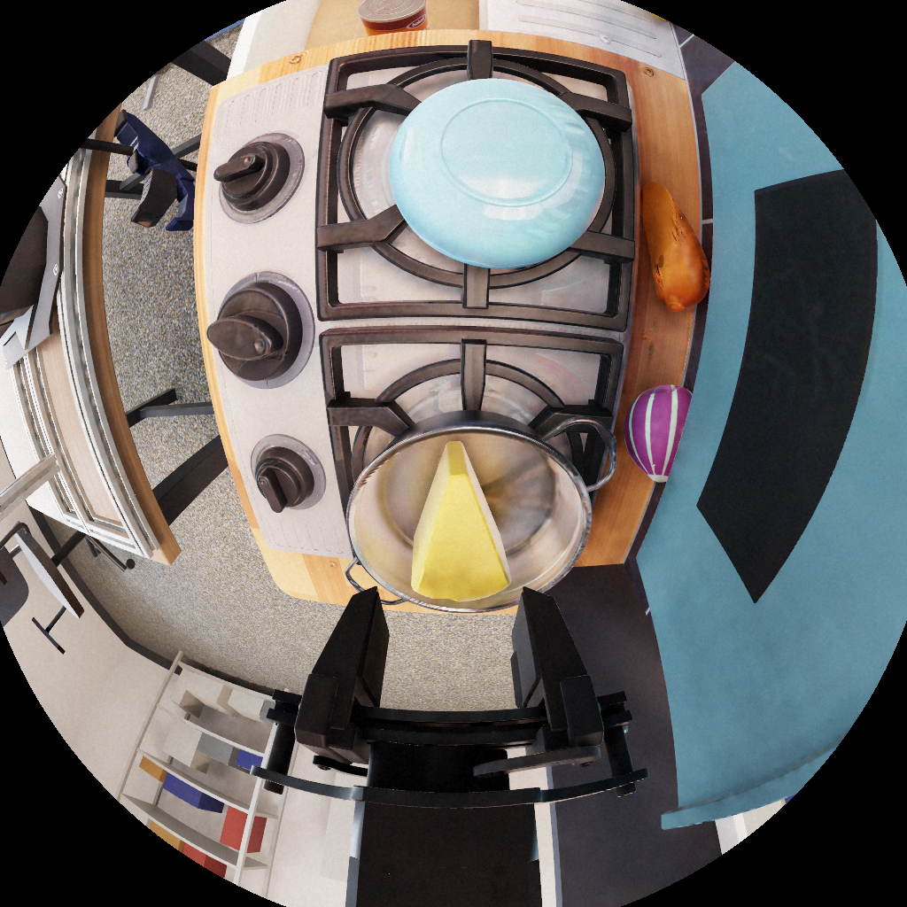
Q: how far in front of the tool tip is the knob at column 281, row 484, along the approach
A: 6.5 centimeters.
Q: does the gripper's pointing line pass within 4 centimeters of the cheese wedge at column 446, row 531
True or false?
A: True.
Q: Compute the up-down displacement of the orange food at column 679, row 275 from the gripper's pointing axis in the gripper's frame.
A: Up by 11.5 centimeters.
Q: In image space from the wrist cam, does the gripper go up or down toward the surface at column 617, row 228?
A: Up.
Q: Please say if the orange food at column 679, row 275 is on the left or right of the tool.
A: Right.
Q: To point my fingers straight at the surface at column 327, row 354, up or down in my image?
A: Up.
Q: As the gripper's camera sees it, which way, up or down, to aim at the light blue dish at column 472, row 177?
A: Up.
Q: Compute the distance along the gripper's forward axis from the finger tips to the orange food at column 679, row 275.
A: 6.3 centimeters.
